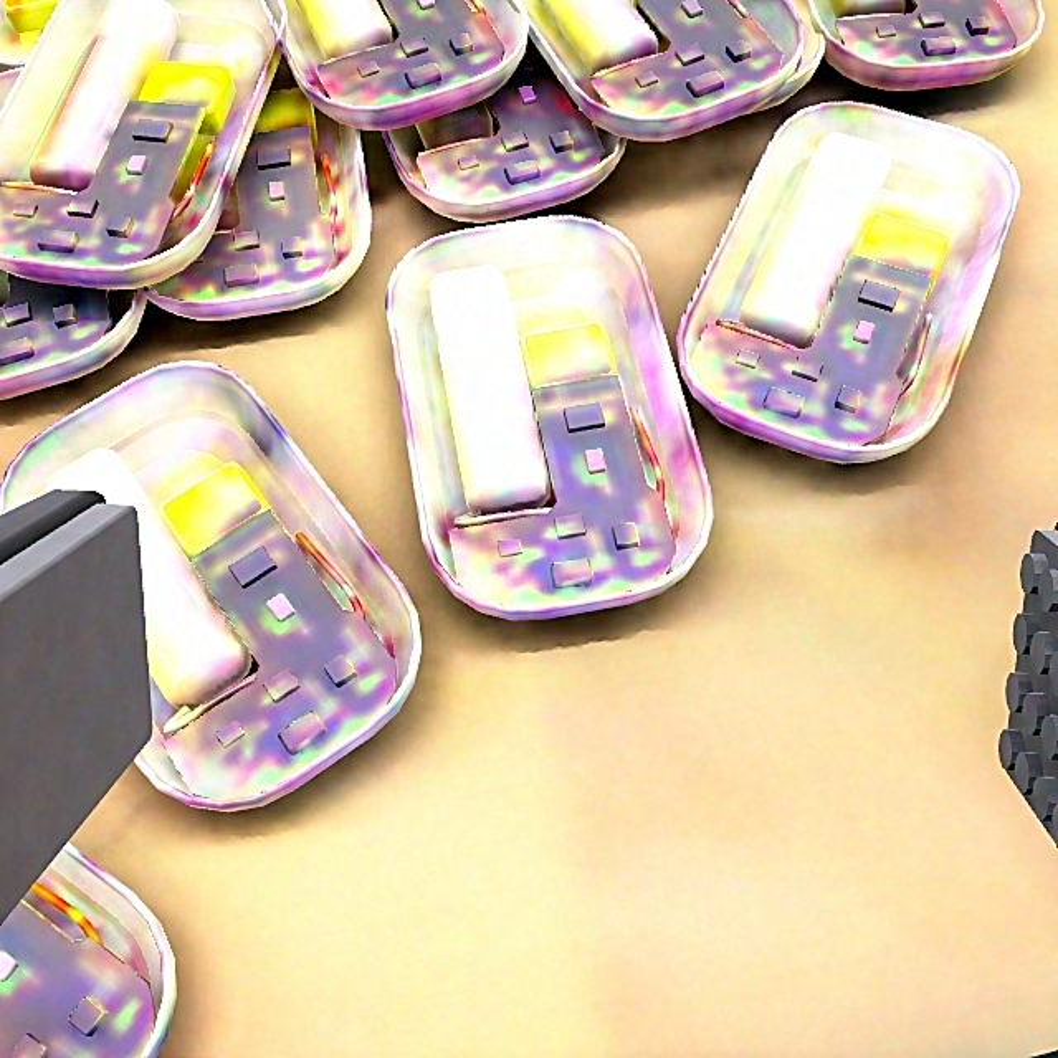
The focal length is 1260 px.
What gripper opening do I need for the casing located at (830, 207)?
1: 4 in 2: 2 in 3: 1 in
2
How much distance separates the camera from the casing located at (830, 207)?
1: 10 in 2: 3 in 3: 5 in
1
